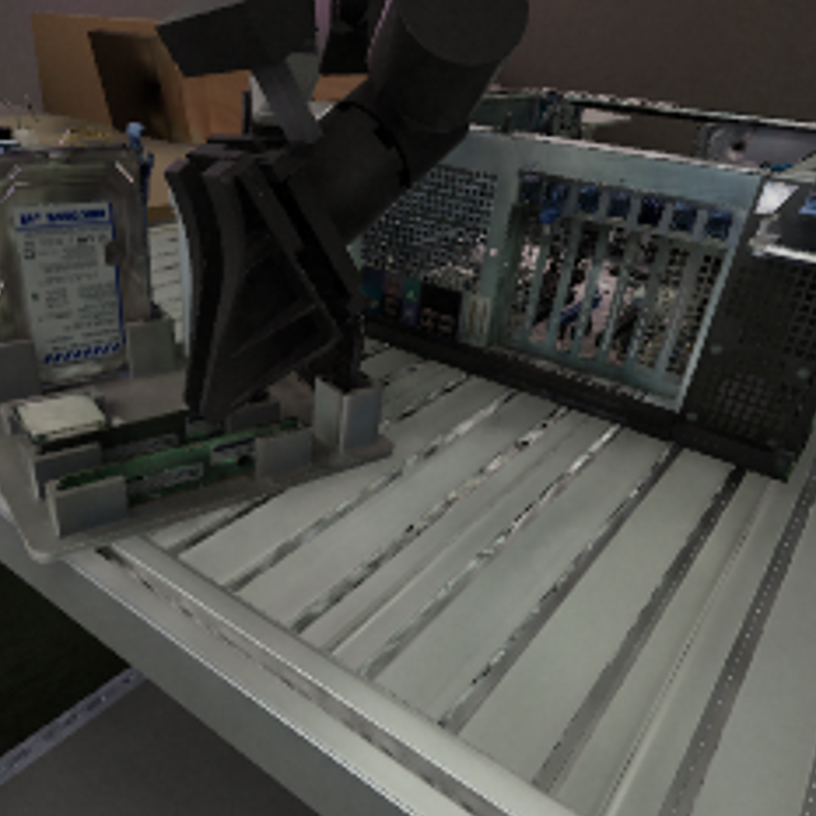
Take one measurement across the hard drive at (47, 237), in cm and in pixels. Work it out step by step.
Actual size ≈ 14.7 cm
Opposite edges: (43, 147), (56, 384)
Size in the image = √((56 - 43)² + (384 - 147)²) = 237 px
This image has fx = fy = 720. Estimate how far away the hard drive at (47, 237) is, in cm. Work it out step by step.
Depth = focal length × actual size / size in the image = 720 × 14.7 / 237 = 44.7 cm
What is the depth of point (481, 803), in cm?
26.5
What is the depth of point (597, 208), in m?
0.478
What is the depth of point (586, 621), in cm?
33.7
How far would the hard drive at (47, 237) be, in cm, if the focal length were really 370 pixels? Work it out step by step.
Depth = focal length × actual size / size in the image = 370 × 14.7 / 237 = 22.9 cm
